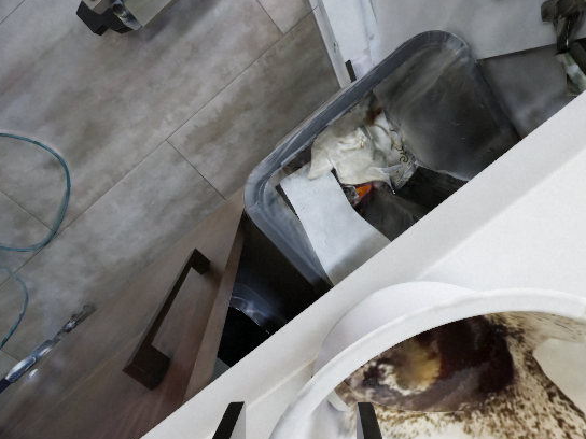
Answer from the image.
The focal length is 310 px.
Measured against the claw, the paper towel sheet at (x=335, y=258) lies right.
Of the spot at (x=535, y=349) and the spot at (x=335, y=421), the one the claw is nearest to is the spot at (x=335, y=421).
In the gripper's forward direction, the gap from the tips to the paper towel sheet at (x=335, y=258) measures forty-four centimetres.
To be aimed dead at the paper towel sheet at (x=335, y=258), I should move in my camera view up.
